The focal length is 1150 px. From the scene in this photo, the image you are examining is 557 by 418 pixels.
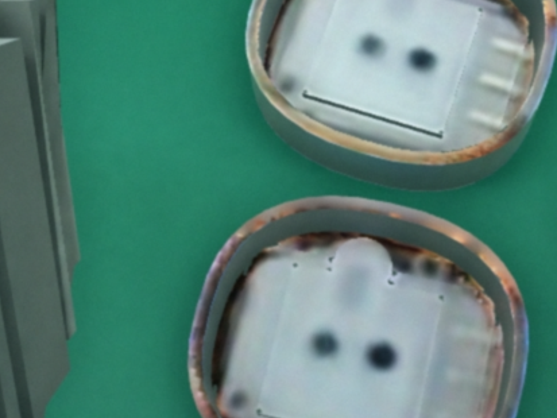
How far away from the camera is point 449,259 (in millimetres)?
106

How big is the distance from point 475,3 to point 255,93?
2.4 centimetres

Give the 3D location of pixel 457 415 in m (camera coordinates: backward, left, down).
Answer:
(-0.101, -0.016, 0.018)

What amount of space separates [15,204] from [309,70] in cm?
5.3

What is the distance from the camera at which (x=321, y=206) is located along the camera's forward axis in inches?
4.01

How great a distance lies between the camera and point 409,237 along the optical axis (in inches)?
4.17

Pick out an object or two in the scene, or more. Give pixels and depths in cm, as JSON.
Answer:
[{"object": "rounded component", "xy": [316, 387], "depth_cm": 10.2}]

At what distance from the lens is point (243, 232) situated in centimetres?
10.2

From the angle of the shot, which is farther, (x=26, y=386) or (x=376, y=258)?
(x=376, y=258)

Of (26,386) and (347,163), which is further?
(347,163)

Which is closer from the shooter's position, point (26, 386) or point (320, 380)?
point (26, 386)

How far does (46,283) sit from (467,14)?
58mm

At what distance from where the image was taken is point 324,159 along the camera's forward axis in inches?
4.30

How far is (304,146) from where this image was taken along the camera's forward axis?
10.9 centimetres

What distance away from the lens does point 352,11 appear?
0.11 m

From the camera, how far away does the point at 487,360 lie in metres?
0.10

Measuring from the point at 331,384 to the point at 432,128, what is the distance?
2.6 centimetres

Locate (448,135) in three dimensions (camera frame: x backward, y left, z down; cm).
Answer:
(-11.0, -1.6, -0.7)
